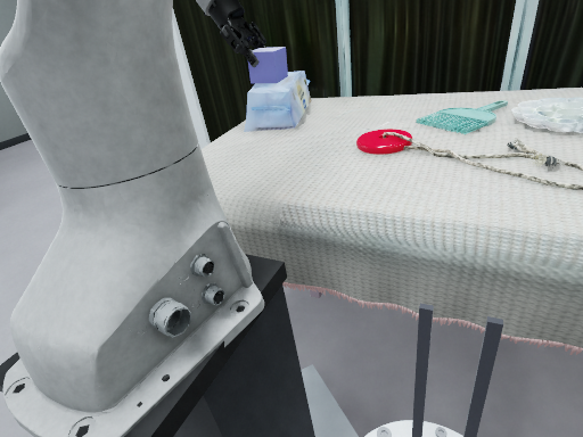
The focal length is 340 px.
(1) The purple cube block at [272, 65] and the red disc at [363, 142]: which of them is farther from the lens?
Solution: the purple cube block
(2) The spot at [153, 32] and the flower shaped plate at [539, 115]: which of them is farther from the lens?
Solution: the flower shaped plate at [539, 115]
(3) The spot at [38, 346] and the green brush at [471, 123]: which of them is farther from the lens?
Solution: the green brush at [471, 123]
